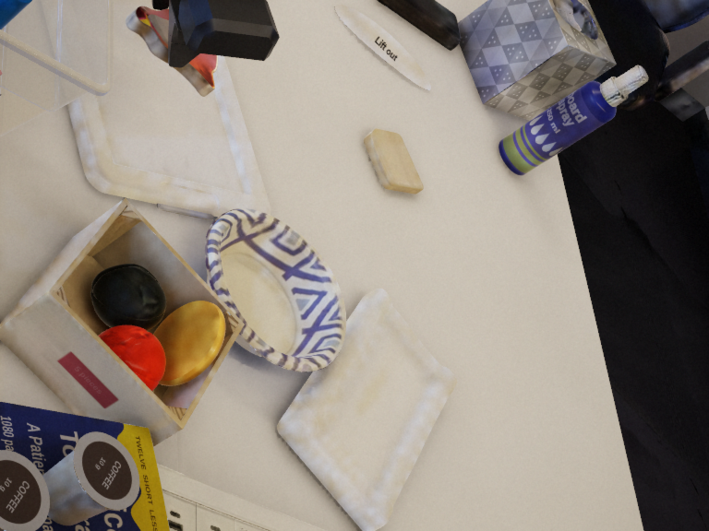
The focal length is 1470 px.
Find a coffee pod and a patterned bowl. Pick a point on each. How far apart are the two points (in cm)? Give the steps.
Coffee pod: pixel (108, 472), depth ≈ 89.3 cm
Patterned bowl: pixel (292, 278), depth ≈ 126.4 cm
Gap across the image ≈ 14.9 cm
Depth gap = 126.4 − 89.3 = 37.1 cm
Total distance = √(gap across the image² + depth gap²) = √(14.9² + 37.1²) = 40.0 cm
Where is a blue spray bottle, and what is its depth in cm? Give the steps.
Location: (536, 147)
Edges: (504, 161), (645, 72)
Size in the image = √((645 − 504)² + (161 − 72)²) = 167 px
Real size ≈ 19.4 cm
Depth = focal length × real size / size in the image = 1470 × 19.4 / 167 = 170.8 cm
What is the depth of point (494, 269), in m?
1.579
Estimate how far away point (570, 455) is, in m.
1.507
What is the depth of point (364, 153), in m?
1.492
